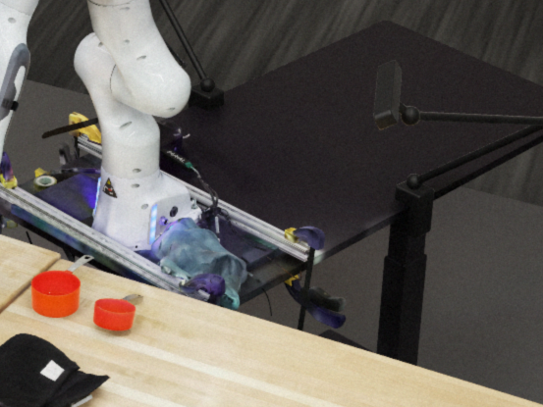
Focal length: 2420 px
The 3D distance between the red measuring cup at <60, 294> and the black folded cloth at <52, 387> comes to 0.3 meters.
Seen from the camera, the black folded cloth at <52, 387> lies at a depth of 4.0 meters.
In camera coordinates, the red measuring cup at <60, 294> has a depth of 4.4 meters.
